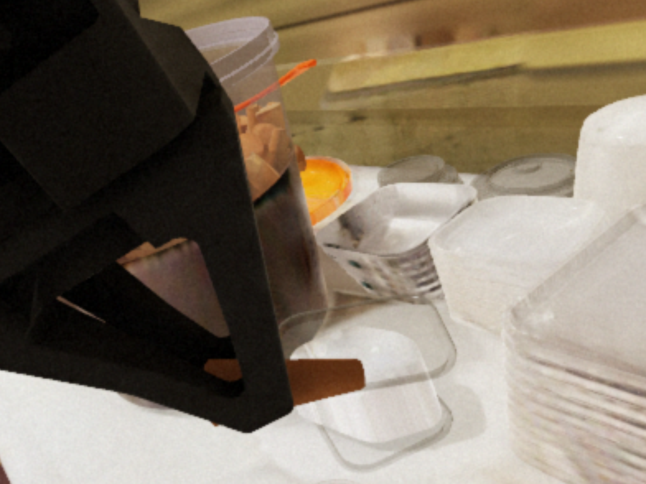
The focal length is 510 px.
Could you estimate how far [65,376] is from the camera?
0.301 feet

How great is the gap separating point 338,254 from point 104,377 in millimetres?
252

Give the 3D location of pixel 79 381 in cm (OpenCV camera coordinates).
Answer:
(-4.9, 2.8, 9.4)

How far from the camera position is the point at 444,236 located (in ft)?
1.023

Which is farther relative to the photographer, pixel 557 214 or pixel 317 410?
pixel 557 214

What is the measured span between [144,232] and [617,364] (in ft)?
0.508

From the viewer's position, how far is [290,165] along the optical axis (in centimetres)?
29.0

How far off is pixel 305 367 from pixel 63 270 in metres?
0.064

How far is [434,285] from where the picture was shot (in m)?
0.329

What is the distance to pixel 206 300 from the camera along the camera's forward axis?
0.256m

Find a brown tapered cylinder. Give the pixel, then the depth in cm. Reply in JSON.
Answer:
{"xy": [312, 371], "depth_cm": 12.4}

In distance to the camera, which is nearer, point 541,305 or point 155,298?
point 155,298

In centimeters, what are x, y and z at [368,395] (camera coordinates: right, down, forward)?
(1.9, 7.1, 22.9)

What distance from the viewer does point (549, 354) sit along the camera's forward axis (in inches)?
7.18

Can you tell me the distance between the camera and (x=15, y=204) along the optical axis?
0.224ft

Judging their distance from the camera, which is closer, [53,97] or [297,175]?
[53,97]

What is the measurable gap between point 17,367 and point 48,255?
2.3cm

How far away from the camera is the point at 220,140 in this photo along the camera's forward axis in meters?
0.071
